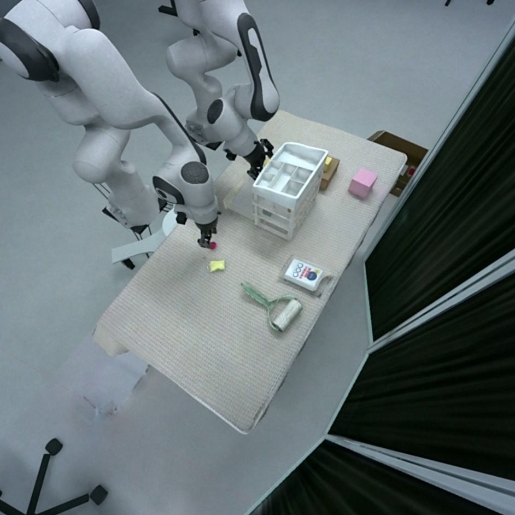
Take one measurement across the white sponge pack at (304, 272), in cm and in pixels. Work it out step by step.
Real size ≈ 12.7 cm
Opposite edges: (285, 264), (320, 280)
Apparent size = √((320 − 285)² + (280 − 264)²) = 38 px
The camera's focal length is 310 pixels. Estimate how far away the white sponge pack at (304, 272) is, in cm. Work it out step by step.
Depth = focal length × real size / apparent size = 310 × 12.7 / 38 = 103.6 cm
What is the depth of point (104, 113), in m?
0.651
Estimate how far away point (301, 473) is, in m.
1.173
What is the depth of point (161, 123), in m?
0.768
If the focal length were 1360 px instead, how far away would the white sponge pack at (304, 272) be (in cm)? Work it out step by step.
Depth = focal length × real size / apparent size = 1360 × 12.7 / 38 = 454.5 cm
